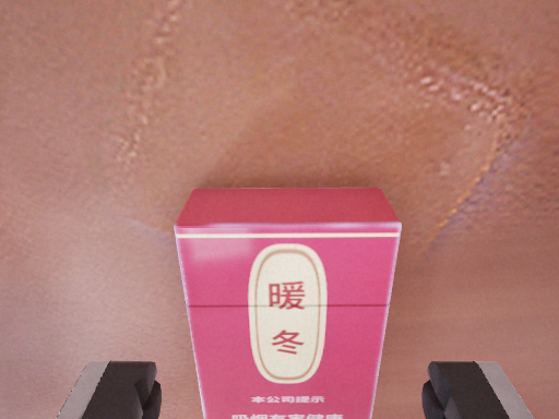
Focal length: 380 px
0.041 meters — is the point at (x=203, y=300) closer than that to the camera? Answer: nope
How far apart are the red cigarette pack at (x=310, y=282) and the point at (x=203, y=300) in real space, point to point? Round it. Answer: 0.03 meters
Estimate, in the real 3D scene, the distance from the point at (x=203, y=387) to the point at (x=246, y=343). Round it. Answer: 0.02 meters
